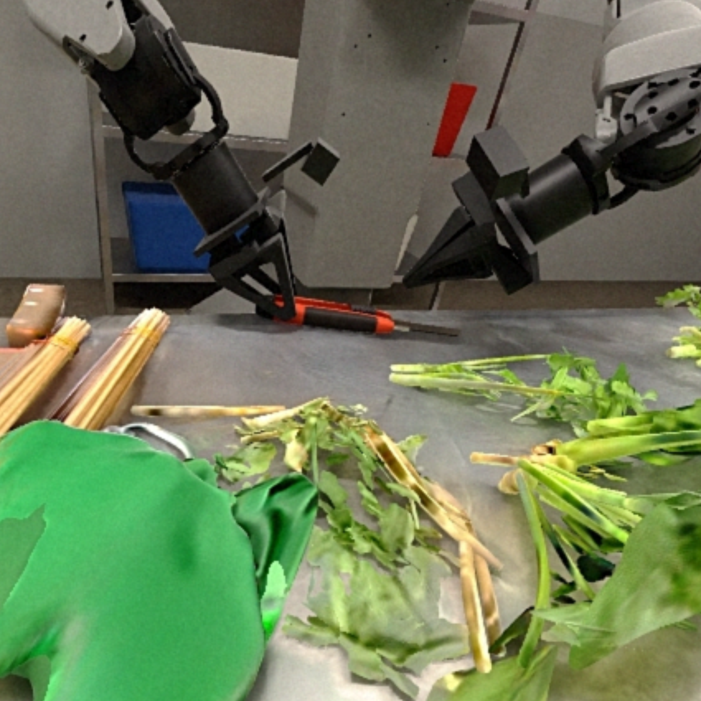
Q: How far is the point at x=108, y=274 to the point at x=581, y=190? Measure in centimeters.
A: 168.5 cm
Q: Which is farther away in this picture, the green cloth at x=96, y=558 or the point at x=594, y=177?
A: The point at x=594, y=177
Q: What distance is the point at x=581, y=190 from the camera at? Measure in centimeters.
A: 45.6 cm
